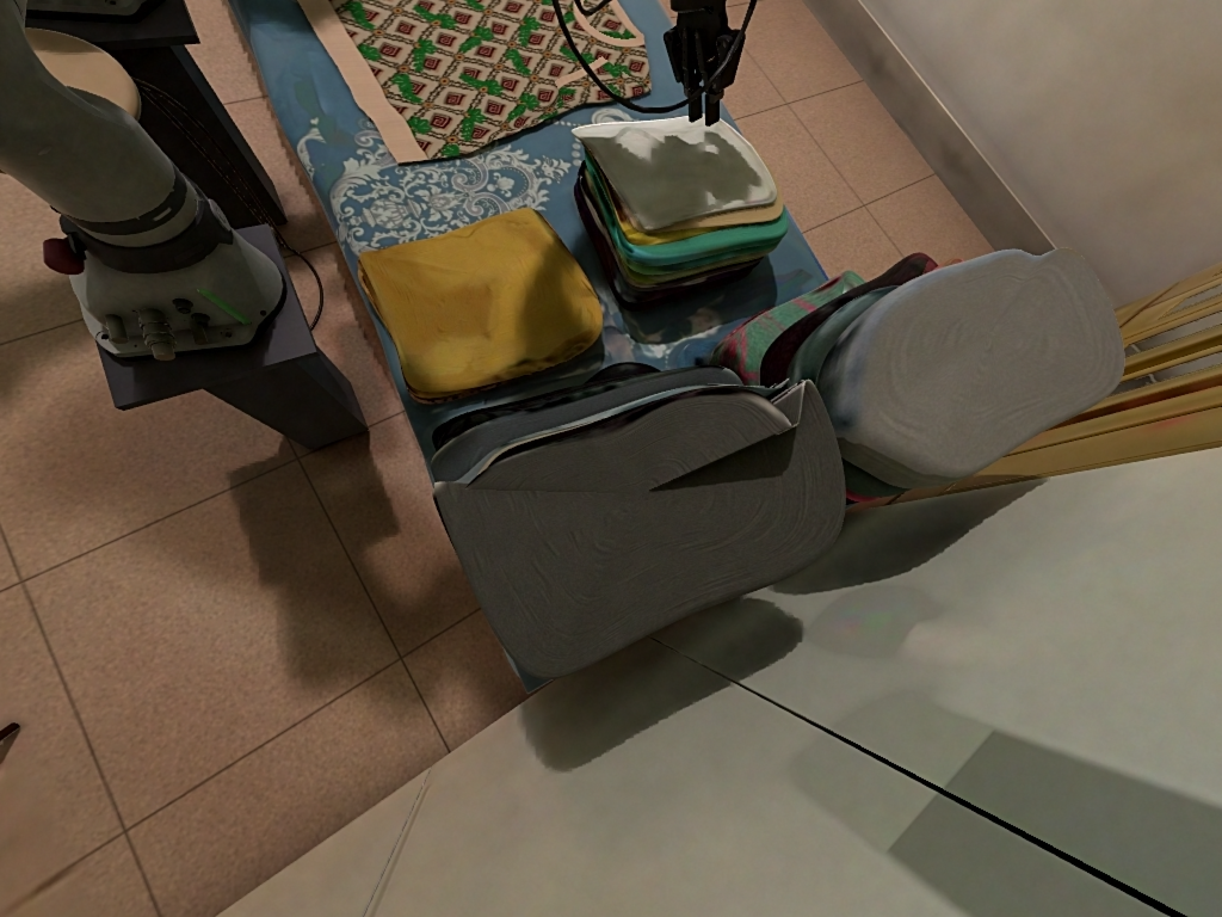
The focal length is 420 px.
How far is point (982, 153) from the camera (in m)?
1.567
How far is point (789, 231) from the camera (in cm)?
84.8
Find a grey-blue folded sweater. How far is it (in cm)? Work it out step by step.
Position in the image: (1041, 345)
Edge pixels: (914, 278), (1010, 452)
Apparent size = sqrt((1010 - 914)**2 + (452 - 278)**2) = 199 px
True size ~ 19.4 cm
Distance from the camera = focal length * true size / apparent size = 420 * 19.4 / 199 = 40.9 cm
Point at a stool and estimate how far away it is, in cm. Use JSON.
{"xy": [76, 60], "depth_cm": 59.9}
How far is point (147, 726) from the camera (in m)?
0.789
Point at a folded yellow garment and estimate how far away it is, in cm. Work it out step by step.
Position in the image: (468, 332)
Edge pixels: (388, 331), (582, 269)
Apparent size = sqrt((582 - 388)**2 + (331 - 269)**2) = 204 px
True size ~ 30.2 cm
Distance from the camera = focal length * true size / apparent size = 420 * 30.2 / 204 = 62.2 cm
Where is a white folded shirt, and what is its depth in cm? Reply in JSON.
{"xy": [724, 168], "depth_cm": 68.3}
